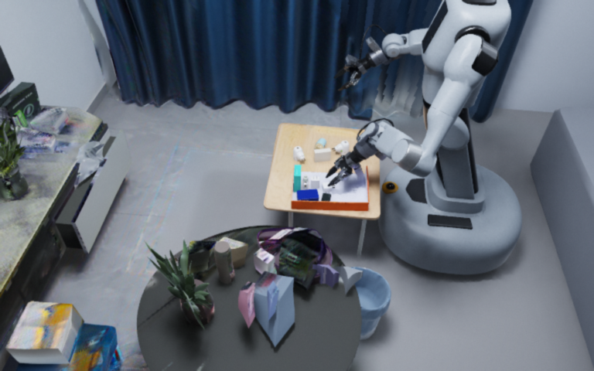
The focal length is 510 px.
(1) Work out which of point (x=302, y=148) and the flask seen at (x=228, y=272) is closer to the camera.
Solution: The flask seen at (x=228, y=272) is nearer.
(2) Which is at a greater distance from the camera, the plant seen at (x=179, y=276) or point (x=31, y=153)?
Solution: Point (x=31, y=153) is further.
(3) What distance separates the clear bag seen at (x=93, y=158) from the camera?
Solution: Somewhere near 217 cm.
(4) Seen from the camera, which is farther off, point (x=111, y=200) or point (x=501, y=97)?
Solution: That would be point (x=501, y=97).
